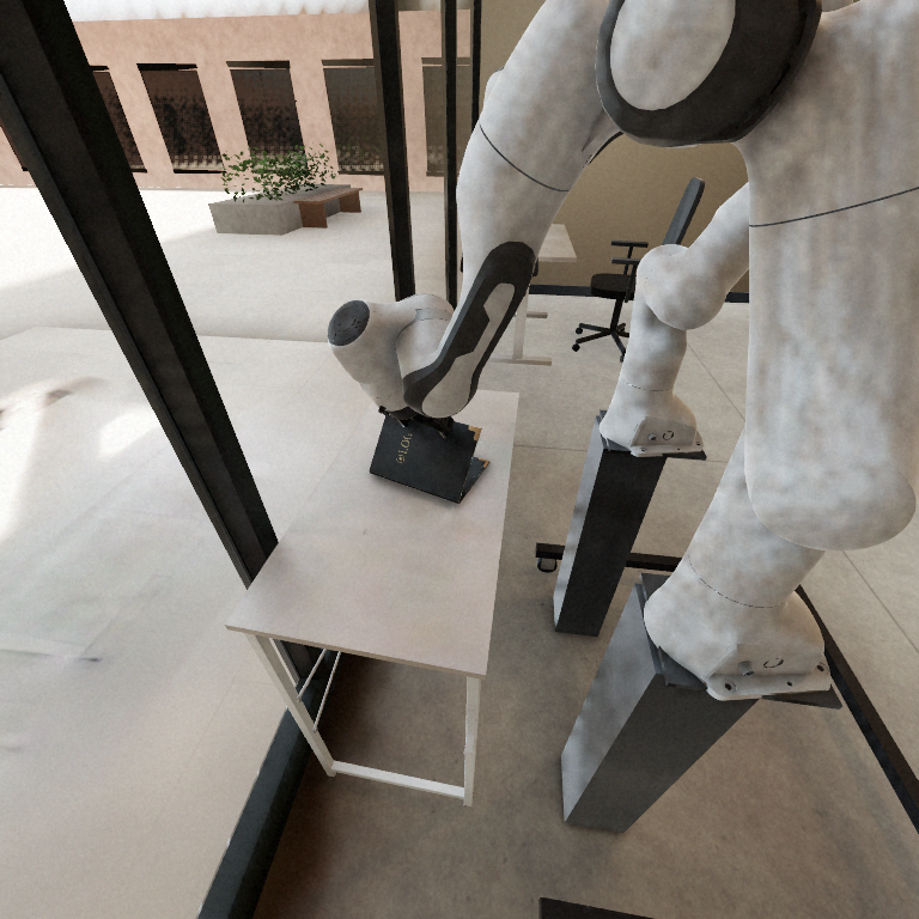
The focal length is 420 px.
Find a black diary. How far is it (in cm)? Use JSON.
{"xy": [406, 450], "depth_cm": 86.7}
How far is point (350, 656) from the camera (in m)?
1.341
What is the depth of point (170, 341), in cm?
55.3
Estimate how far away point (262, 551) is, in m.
0.813
